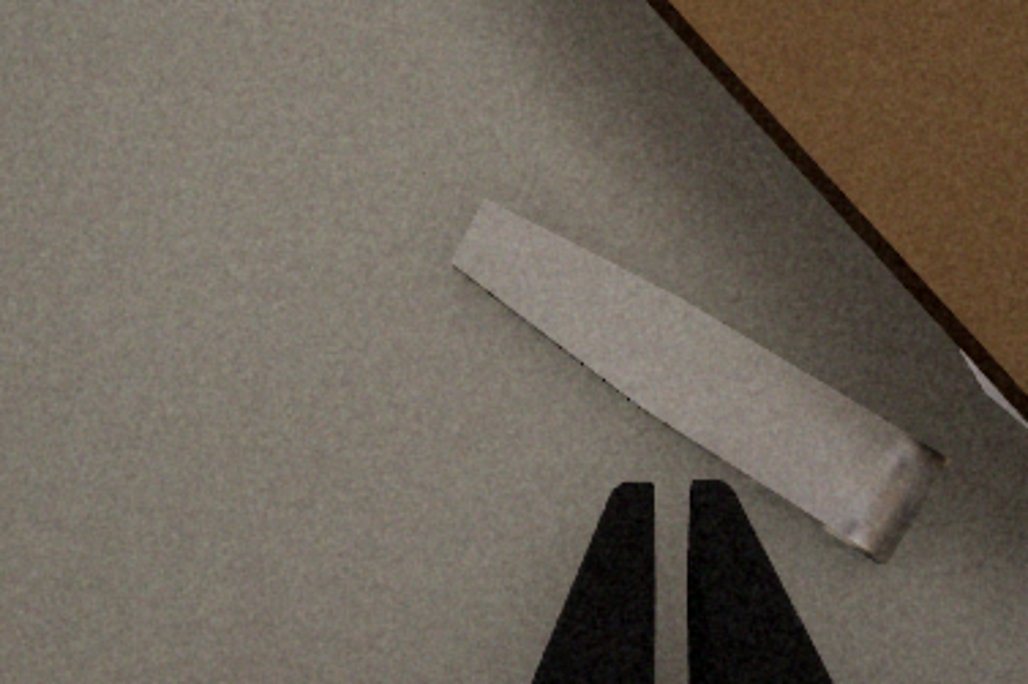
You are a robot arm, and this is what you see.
Query: How long is the small white strip at pixel 661,369 please, in millimeters?
Result: 67 mm
Query: Before I do anything, I need to know how wide the small white strip at pixel 661,369 is. Give it in millimeters.
Result: 15 mm
Query: Please report the distance between the lens and the small white strip at pixel 661,369. Give it in millimeters.
Result: 140 mm
